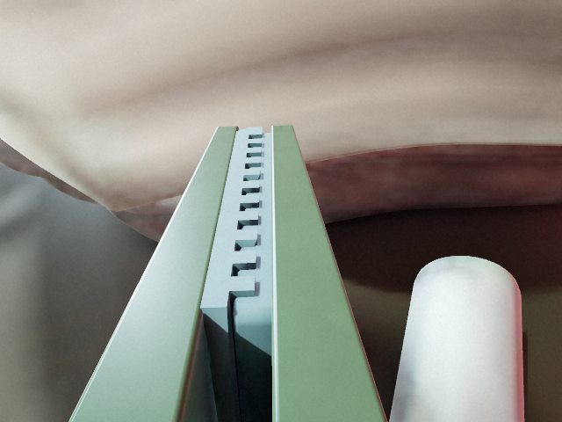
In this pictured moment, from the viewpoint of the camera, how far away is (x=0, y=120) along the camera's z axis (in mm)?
165

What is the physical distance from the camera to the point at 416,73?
152 mm

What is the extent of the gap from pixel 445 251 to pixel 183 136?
0.194 m

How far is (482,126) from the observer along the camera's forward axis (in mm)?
171

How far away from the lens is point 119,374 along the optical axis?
31mm

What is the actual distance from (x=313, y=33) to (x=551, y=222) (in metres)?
0.254

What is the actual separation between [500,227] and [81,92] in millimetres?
263

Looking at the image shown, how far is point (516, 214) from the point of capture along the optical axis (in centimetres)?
31.9

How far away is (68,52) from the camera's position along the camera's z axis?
0.430 feet

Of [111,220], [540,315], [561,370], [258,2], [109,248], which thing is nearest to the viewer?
[258,2]

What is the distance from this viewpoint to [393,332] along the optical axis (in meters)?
0.249

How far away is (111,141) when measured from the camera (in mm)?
153

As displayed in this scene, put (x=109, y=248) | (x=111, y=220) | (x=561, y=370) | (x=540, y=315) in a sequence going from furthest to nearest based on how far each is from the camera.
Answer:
(x=111, y=220) → (x=109, y=248) → (x=540, y=315) → (x=561, y=370)

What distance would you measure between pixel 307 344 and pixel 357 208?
0.279 metres

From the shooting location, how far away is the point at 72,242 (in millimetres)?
334

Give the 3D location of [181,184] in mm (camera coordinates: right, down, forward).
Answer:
(-35, -9, 170)

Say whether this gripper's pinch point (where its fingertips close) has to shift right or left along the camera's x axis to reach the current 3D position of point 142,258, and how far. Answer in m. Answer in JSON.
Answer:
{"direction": "left", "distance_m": 0.084}

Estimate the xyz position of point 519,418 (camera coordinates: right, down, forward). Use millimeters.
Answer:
(83, 72, 171)

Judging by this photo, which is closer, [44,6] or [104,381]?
[104,381]

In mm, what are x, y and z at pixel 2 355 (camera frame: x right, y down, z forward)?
(-160, 83, 280)

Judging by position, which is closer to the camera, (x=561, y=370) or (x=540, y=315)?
(x=561, y=370)

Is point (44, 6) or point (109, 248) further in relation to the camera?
point (109, 248)

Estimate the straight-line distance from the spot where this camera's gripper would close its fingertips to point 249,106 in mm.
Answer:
73

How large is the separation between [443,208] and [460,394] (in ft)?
0.565

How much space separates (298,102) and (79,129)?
67 millimetres

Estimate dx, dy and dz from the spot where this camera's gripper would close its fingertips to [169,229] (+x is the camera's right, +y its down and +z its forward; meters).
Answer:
(-0.007, 0.004, -0.035)

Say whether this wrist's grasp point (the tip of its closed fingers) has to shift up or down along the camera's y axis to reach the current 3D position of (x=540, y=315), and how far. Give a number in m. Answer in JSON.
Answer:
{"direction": "down", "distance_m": 0.057}
